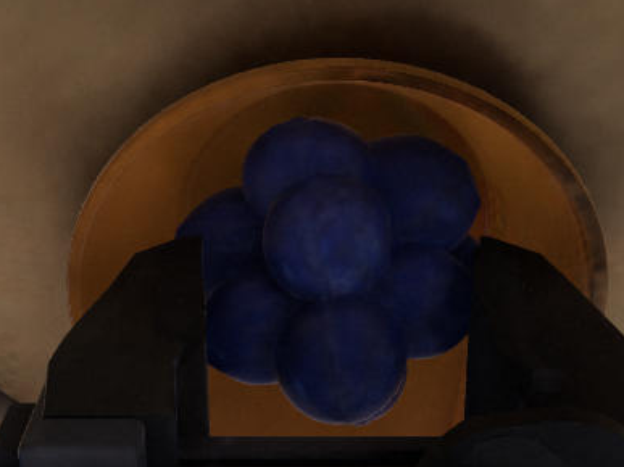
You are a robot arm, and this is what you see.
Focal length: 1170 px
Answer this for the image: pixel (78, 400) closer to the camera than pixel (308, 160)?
Yes

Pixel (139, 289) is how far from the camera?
~0.148 metres

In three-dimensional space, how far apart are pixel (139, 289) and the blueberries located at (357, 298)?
~0.028 metres

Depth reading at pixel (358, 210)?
~0.153 metres

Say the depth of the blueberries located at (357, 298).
~0.154 metres

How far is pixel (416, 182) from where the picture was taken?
~0.159 metres

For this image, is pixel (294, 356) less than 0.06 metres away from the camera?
No

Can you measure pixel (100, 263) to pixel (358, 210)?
~0.043 metres

